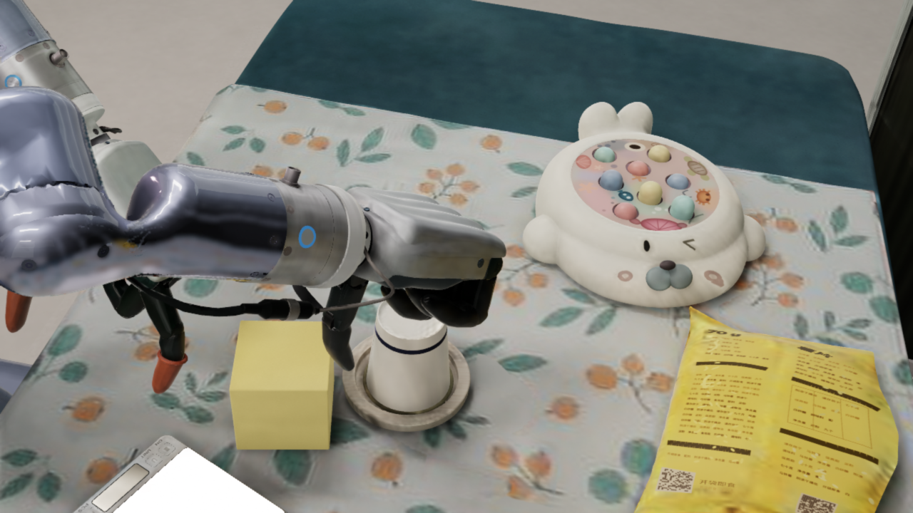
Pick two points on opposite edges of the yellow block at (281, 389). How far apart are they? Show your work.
Actual span ≈ 9.7 cm
Opposite edges: (281, 321), (281, 449)
Span in pixels = 449 - 321 = 128 px
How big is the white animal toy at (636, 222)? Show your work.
Actual span ≈ 21.0 cm
Opposite edges: (557, 153), (719, 294)
Span in pixels = √((719 - 557)² + (294 - 153)²) = 215 px
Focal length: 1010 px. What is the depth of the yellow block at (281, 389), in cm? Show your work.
Distance from the camera = focal length × actual span / span in pixels = 1010 × 9.7 / 128 = 76.5 cm
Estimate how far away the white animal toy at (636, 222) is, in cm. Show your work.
Distance from the camera = focal length × actual span / span in pixels = 1010 × 21.0 / 215 = 98.7 cm
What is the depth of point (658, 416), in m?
0.818
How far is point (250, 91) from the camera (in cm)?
112.7
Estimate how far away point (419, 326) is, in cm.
76.6
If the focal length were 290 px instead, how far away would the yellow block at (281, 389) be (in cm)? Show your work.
Distance from the camera = focal length × actual span / span in pixels = 290 × 9.7 / 128 = 22.0 cm
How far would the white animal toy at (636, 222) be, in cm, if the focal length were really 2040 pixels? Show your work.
Distance from the camera = focal length × actual span / span in pixels = 2040 × 21.0 / 215 = 199.3 cm
